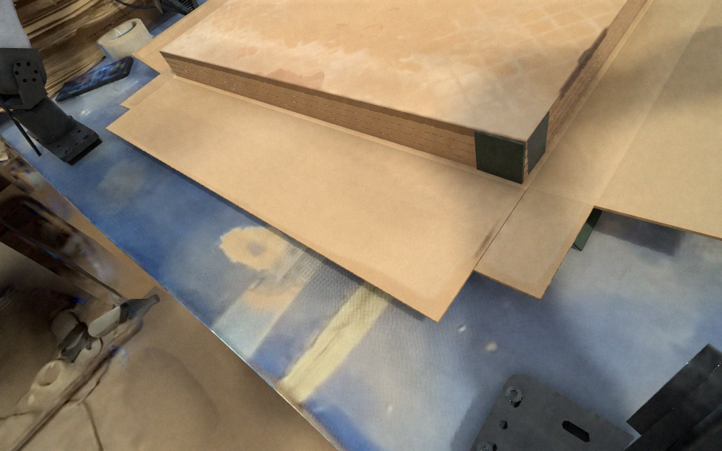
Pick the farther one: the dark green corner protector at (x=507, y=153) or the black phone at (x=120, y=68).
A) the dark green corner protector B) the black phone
B
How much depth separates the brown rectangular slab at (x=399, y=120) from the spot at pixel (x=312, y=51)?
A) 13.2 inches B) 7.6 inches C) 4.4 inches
C
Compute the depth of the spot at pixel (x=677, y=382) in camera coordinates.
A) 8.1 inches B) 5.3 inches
B
